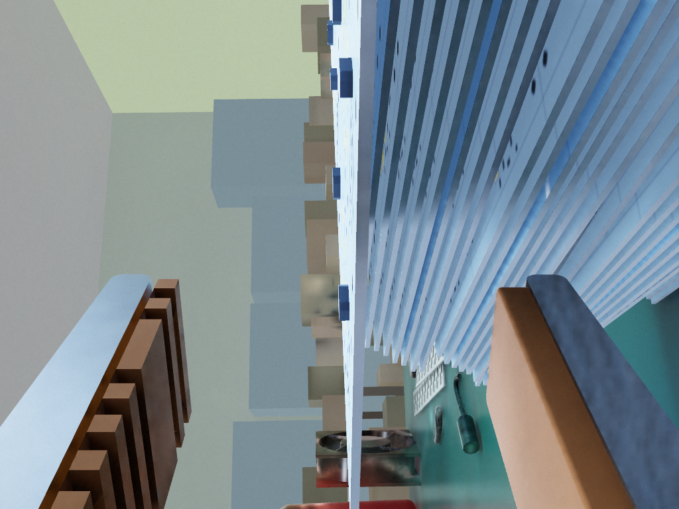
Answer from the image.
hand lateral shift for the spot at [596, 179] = right by 0.04 m
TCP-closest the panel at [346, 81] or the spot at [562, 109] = the panel at [346, 81]
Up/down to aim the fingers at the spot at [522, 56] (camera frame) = up
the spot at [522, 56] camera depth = 0.11 m
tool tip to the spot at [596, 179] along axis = 0.05 m
